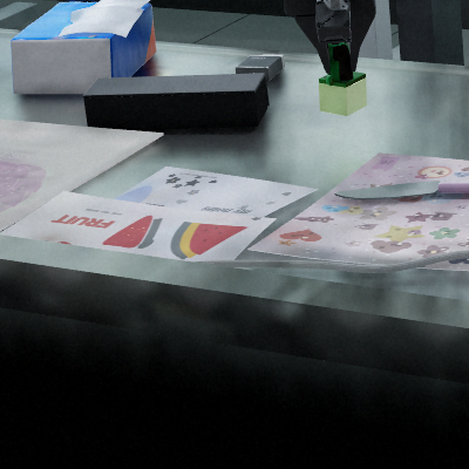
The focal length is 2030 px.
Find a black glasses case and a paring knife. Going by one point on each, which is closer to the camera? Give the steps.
Black glasses case: pixel (167, 96), depth: about 176.4 cm
Paring knife: pixel (385, 194), depth: about 156.4 cm
Depths: 156.4 < 176.4
Closer: paring knife
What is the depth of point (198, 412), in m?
1.377
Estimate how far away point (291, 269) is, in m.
1.455
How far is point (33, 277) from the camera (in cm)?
140.6
